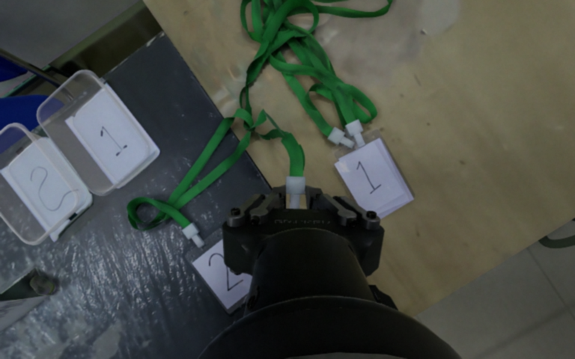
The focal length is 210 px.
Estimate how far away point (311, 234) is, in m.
0.088
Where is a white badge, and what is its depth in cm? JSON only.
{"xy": [376, 178], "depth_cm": 31.8}
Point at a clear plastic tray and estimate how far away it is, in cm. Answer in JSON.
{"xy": [98, 137], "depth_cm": 34.9}
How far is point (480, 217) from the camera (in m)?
0.317
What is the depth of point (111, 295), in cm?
35.2
